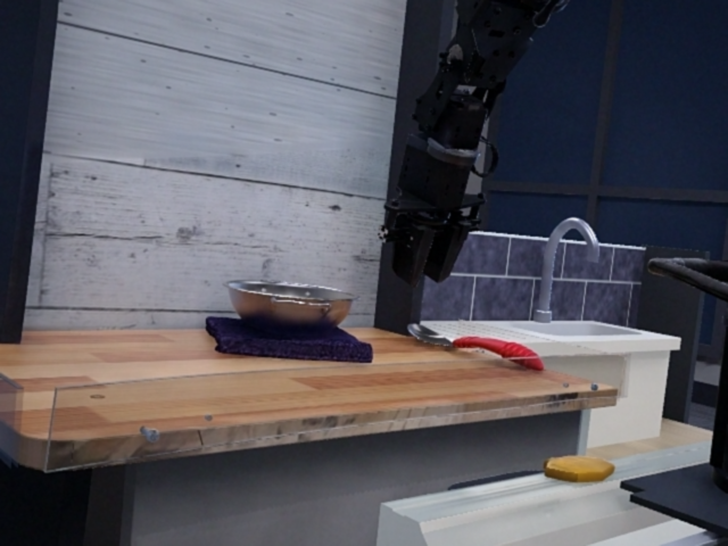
the silver metal bowl @ (286, 313) camera distance	56.0 cm
the spoon @ (490, 344) z distance from camera	63.0 cm
depth to the spot at pixel (461, 114)	58.5 cm
viewer distance to the spot at pixel (612, 466)	34.7 cm
the spot at pixel (35, 331) camera depth	56.4 cm
the spoon @ (490, 344)–the spot at pixel (612, 466) distance	28.4 cm
distance between the silver metal bowl @ (286, 313) and the spot at pixel (35, 331)	17.0 cm
